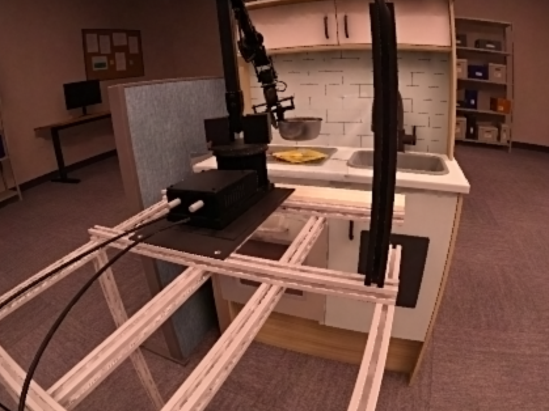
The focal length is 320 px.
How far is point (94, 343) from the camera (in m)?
1.077
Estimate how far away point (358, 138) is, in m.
0.888
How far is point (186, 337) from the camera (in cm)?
101.0
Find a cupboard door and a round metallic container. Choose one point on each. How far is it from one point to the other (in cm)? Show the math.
Cupboard door: pixel (319, 16), depth ≈ 74.1 cm
Round metallic container: pixel (300, 126), depth ≈ 72.6 cm
Offset in the image plane ≈ 32.6 cm
Depth offset = 74.1 − 72.6 = 1.5 cm
Distance = √(offset in the image plane² + depth offset²) = √(32.6² + 1.5²) = 32.6 cm
